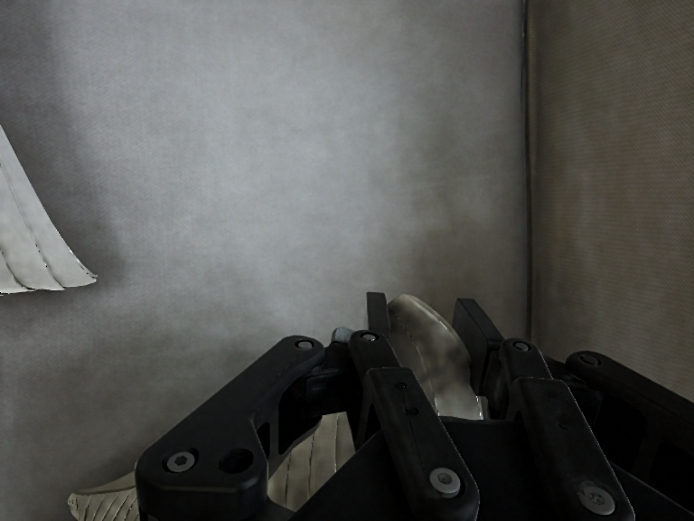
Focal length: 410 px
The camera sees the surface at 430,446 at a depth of 76 mm.
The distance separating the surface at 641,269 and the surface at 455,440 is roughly 243 mm.
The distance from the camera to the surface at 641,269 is 264 mm.
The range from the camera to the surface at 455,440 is 88 mm.
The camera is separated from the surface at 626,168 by 266 mm.
